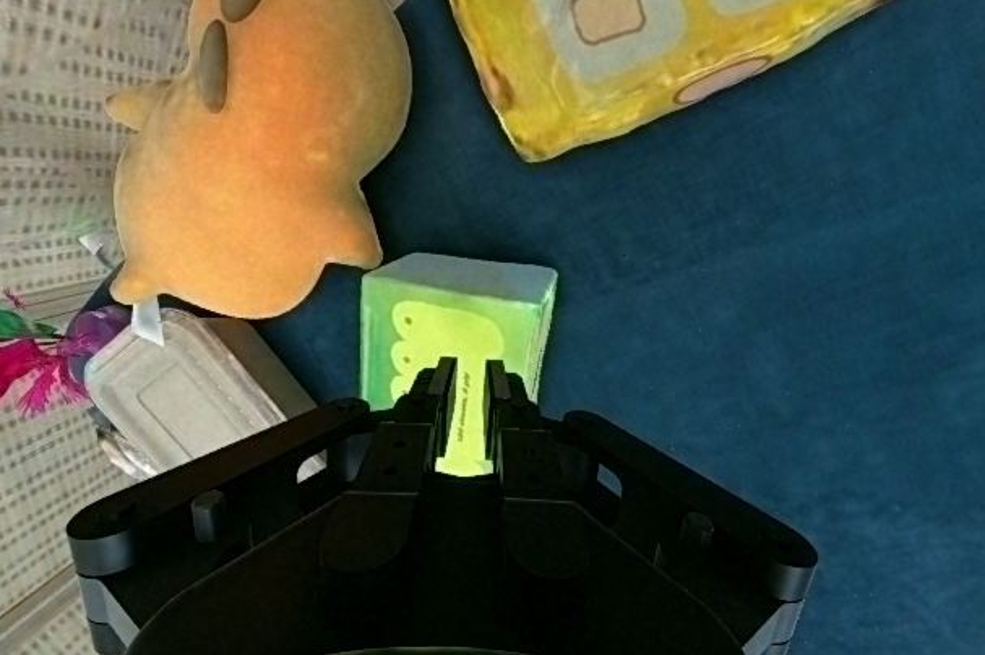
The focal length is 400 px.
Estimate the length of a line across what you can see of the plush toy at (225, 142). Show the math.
Real size ≈ 14.0 cm
Edges: (123, 124), (371, 168)
Size in the image = √((371 - 123)² + (168 - 124)²) = 252 px
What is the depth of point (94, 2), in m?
0.369
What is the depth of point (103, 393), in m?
0.281
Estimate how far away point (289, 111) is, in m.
0.178
